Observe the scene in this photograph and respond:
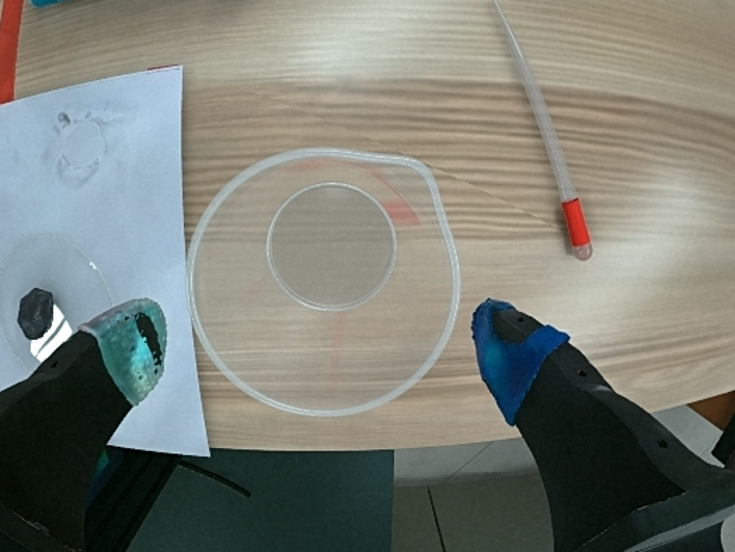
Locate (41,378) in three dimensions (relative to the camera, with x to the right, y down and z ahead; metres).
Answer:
(-0.072, 0.024, 0.076)

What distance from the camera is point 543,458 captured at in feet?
0.321

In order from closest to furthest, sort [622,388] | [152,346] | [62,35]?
[152,346] < [62,35] < [622,388]

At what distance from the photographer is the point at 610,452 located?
72 mm

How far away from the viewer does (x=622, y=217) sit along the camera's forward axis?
0.214 metres

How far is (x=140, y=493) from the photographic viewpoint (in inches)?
12.08

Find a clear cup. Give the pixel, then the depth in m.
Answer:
(289, 235), 0.199 m

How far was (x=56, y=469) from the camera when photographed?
0.076 meters

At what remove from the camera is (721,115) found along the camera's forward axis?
0.670 feet

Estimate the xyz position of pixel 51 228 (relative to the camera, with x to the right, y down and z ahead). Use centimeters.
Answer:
(-17.6, -2.5, 19.7)

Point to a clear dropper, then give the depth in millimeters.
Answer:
(577, 232), 204 millimeters

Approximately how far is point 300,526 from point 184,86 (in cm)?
52.9

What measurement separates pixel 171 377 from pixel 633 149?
0.937 ft

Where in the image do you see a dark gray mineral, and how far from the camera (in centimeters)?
(37,308), 18.5 centimeters

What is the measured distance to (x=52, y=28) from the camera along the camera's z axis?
17.5 cm

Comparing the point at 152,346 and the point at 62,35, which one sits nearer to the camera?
the point at 152,346

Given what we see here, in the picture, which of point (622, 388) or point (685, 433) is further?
point (685, 433)

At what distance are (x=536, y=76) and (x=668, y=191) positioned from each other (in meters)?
0.107

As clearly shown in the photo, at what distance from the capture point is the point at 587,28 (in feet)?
0.630

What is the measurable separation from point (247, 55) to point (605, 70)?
191mm
